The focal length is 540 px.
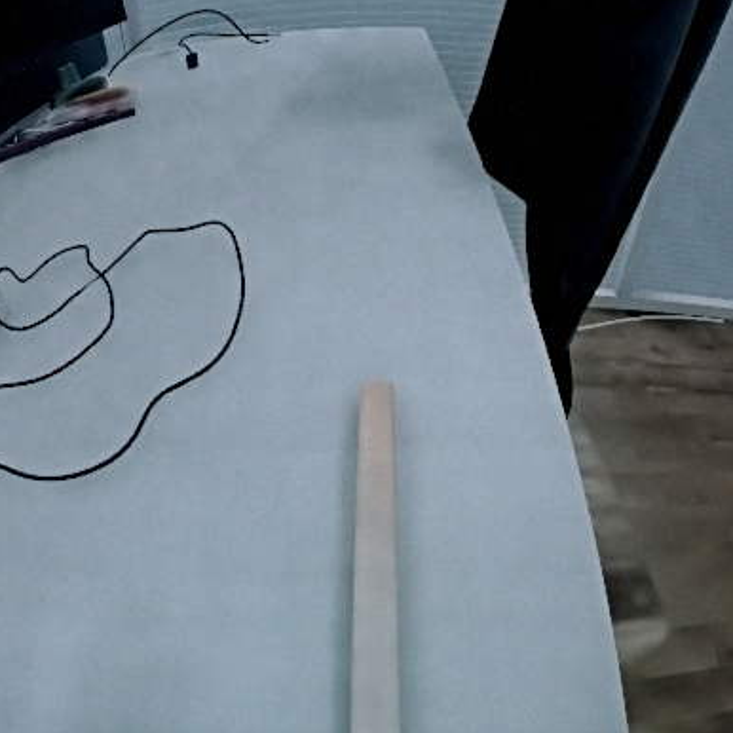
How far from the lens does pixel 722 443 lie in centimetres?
111.2

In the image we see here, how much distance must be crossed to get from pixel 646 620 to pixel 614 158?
33.11 inches

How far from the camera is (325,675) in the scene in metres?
0.14

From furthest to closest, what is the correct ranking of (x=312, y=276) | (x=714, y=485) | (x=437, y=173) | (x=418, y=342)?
(x=714, y=485) > (x=437, y=173) > (x=312, y=276) > (x=418, y=342)

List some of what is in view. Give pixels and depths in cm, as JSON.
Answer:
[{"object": "black office chair", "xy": [614, 69], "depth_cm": 39.7}]

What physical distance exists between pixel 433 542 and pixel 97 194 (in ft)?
1.26

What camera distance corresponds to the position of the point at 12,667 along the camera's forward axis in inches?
5.29

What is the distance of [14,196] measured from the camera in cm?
42.6

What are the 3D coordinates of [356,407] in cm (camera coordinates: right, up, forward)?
(-0.4, -1.6, 21.3)

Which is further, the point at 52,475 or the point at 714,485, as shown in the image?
the point at 714,485

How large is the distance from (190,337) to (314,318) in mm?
59

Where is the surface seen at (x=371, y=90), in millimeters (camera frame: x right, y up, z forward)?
(3, 312, 559)

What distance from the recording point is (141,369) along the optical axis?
23.5 centimetres

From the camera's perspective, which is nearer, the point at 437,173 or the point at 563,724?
the point at 563,724

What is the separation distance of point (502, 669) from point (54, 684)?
142mm

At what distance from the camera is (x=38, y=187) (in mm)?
432

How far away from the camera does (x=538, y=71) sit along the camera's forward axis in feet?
1.79

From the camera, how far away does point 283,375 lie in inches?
8.95
